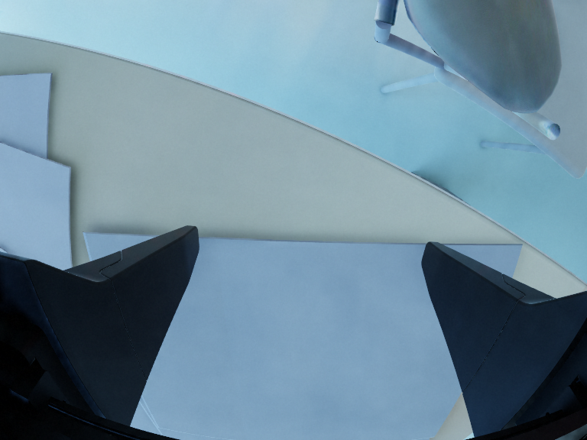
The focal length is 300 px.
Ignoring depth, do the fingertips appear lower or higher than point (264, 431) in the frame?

higher

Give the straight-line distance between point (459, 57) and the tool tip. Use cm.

16.9

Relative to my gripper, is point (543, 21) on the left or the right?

right

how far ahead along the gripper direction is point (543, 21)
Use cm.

15.6

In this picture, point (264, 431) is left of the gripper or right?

left

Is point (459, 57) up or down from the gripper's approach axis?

up

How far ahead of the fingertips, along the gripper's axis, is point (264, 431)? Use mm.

32

